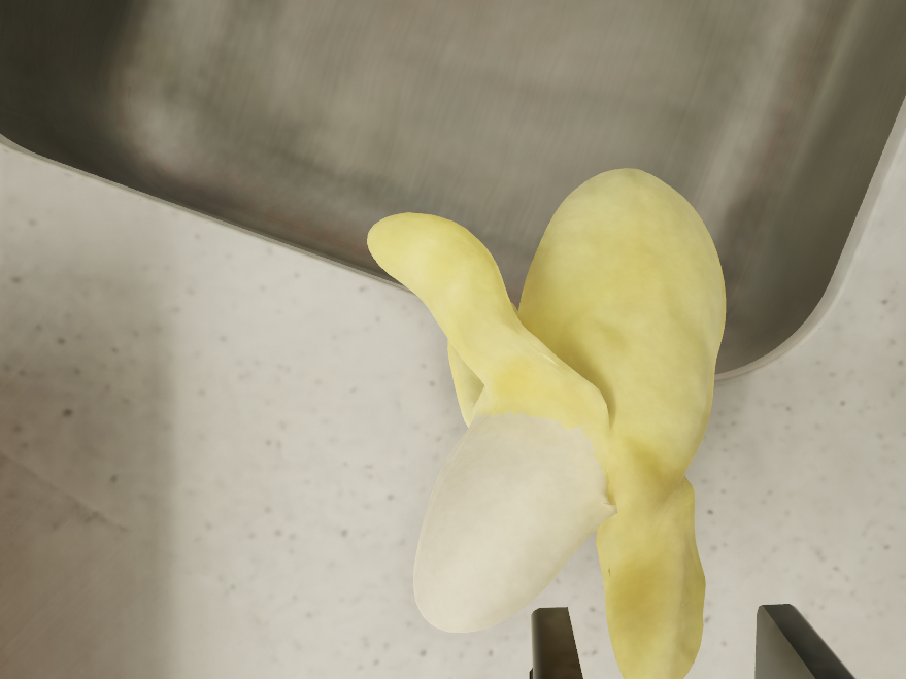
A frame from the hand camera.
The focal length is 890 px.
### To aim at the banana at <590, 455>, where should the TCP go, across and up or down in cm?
Left: 1.0 cm / up: 3.0 cm.

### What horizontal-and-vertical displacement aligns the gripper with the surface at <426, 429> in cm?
Left: 5.0 cm / up: 2.3 cm.

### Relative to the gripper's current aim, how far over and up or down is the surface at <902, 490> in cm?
Right: 8.6 cm / up: 0.5 cm.

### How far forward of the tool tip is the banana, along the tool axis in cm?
Approximately 2.9 cm.

